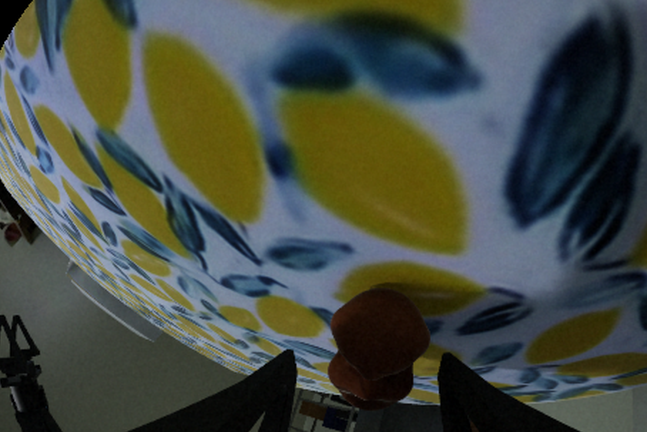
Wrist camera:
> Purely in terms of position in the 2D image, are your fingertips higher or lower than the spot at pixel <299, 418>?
higher
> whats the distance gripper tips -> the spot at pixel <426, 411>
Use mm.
254 mm
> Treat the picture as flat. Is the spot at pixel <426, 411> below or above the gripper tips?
below
